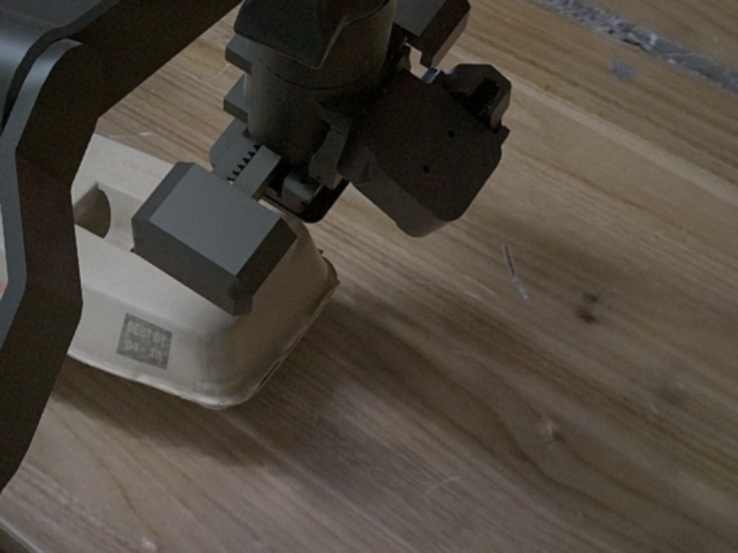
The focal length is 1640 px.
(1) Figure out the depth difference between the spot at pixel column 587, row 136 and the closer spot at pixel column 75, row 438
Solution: approximately 14.1 cm
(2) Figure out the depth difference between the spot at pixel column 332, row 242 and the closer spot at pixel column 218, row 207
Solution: approximately 18.0 cm
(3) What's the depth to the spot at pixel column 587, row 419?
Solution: approximately 78.2 cm
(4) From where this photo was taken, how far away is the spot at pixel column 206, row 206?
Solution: approximately 68.0 cm
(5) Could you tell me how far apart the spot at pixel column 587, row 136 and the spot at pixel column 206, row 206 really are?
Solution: approximately 30.6 cm
